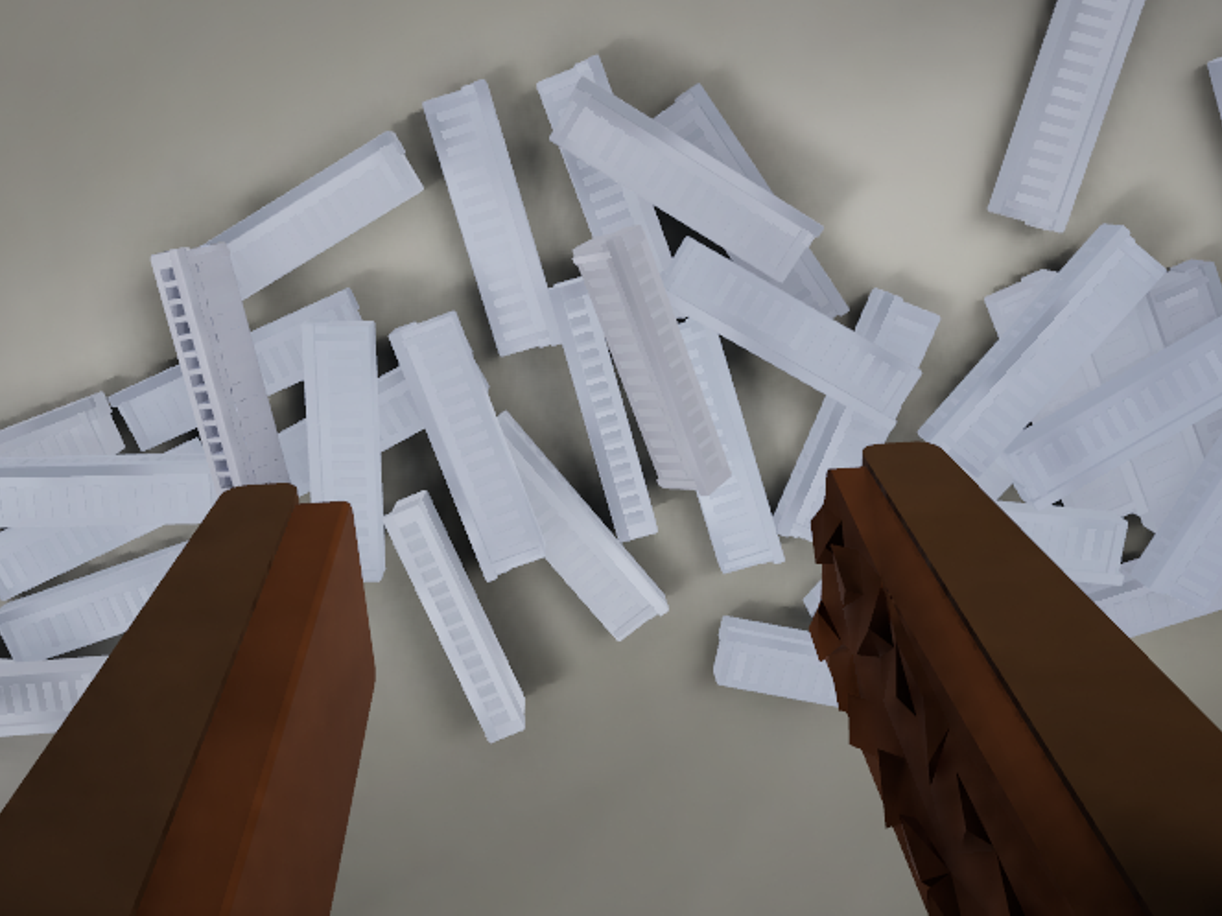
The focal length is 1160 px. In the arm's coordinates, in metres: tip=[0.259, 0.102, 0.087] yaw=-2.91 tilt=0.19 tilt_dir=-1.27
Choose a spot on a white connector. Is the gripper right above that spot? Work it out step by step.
White connector: at (188, 273)
Where the gripper would land: (569, 366)
Error right in the image ≈ -0.041 m
Error up in the image ≈ 0.015 m
Image right, in the arm's axes = (cos(yaw), sin(yaw)) = (cos(-2.91), sin(-2.91)) = (-0.973, -0.230)
Image up, in the arm's axes = (-sin(yaw), cos(yaw)) = (0.230, -0.973)
Move = error right · image right + error up · image up = -0.041 · (-0.973, -0.230) + 0.015 · (0.230, -0.973) = (0.043, -0.005) m
Target = tip + move = (0.259, 0.102) + (0.043, -0.005) = (0.302, 0.097) m
Length of the move = √(0.043² + (-0.005)²) = 0.043 m
Lined up (within 0.02 m)? 0.043 ≥ 0.02, so no
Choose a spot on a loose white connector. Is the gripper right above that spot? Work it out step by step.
Loose white connector: at (34, 703)
Where the gripper would land: (569, 366)
Error right in the image ≈ -0.067 m
Error up in the image ≈ -0.037 m
Image right, in the arm's axes = (cos(yaw), sin(yaw)) = (cos(-2.91), sin(-2.91)) = (-0.973, -0.230)
Image up, in the arm's axes = (-sin(yaw), cos(yaw)) = (0.230, -0.973)
Move = error right · image right + error up · image up = -0.067 · (-0.973, -0.230) + (-0.037) · (0.230, -0.973) = (0.057, 0.051) m
Target = tip + move = (0.259, 0.102) + (0.057, 0.051) = (0.316, 0.153) m
Length of the move = √(0.057² + 0.051²) = 0.076 m
Lined up (within 0.02 m)? 0.076 ≥ 0.02, so no
